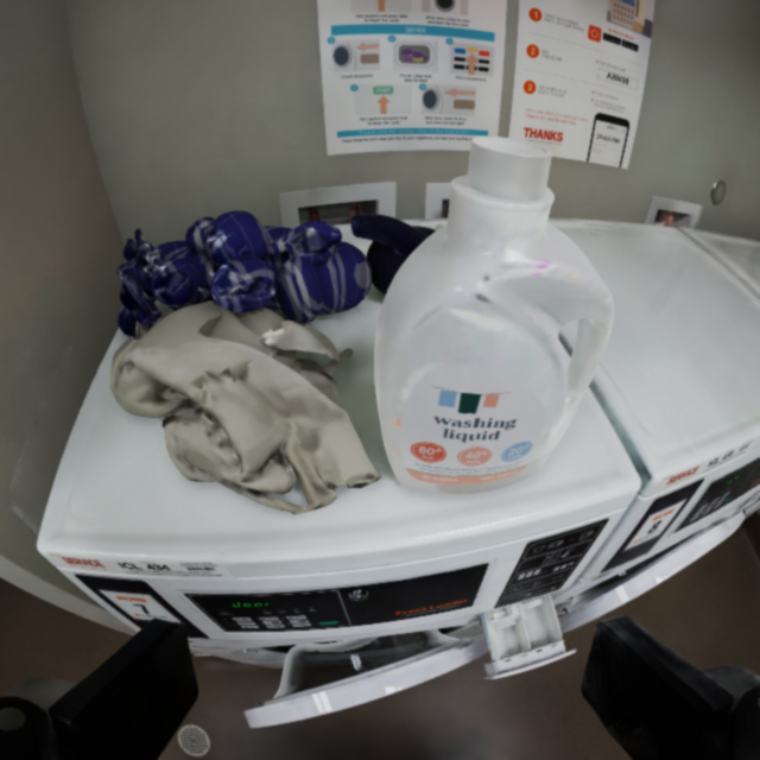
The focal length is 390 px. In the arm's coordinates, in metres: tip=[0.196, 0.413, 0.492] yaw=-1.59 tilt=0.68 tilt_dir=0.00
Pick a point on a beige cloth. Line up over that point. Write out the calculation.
Beige cloth: at (228, 406)
Going straight down, the gripper lands at: (387, 675)
Gap right in the image ≈ -0.139 m
Gap up in the image ≈ 0.202 m
Image right, in the arm's axes = (cos(yaw), sin(yaw)) = (cos(-1.59), sin(-1.59)) = (-0.019, -1.000)
Image up, in the arm's axes = (-sin(yaw), cos(yaw)) = (1.000, -0.019)
Move = gap right × image right + gap up × image up = -0.139 × (-0.019, -1.000) + 0.202 × (1.000, -0.019) = (0.205, 0.135) m
Goal = tip + move = (0.196, 0.413) + (0.205, 0.135) = (0.401, 0.548) m
Distance to move = √(0.205² + 0.135²) = 0.245 m
Lined up before the move (within 0.02 m)? 0.245 ≥ 0.02, so no
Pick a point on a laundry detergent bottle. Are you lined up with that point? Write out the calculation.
Laundry detergent bottle: at (491, 299)
Going straight down, the gripper lands at: (387, 675)
Gap right in the image ≈ 0.057 m
Gap up in the image ≈ 0.167 m
Image right, in the arm's axes = (cos(yaw), sin(yaw)) = (cos(-1.59), sin(-1.59)) = (-0.019, -1.000)
Image up, in the arm's axes = (-sin(yaw), cos(yaw)) = (1.000, -0.019)
Move = gap right × image right + gap up × image up = 0.057 × (-0.019, -1.000) + 0.167 × (1.000, -0.019) = (0.166, -0.060) m
Goal = tip + move = (0.196, 0.413) + (0.166, -0.060) = (0.362, 0.353) m
Distance to move = √(0.166² + (-0.060)²) = 0.177 m
Lined up (within 0.02 m)? 0.177 ≥ 0.02, so no
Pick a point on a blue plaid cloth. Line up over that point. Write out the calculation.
Blue plaid cloth: at (238, 260)
Going straight down, the gripper lands at: (387, 675)
Gap right in the image ≈ -0.170 m
Gap up in the image ≈ 0.384 m
Image right, in the arm's axes = (cos(yaw), sin(yaw)) = (cos(-1.59), sin(-1.59)) = (-0.019, -1.000)
Image up, in the arm's axes = (-sin(yaw), cos(yaw)) = (1.000, -0.019)
Move = gap right × image right + gap up × image up = -0.170 × (-0.019, -1.000) + 0.384 × (1.000, -0.019) = (0.387, 0.163) m
Goal = tip + move = (0.196, 0.413) + (0.387, 0.163) = (0.583, 0.576) m
Distance to move = √(0.387² + 0.163²) = 0.420 m
Lined up before the move (within 0.02 m)? 0.420 ≥ 0.02, so no
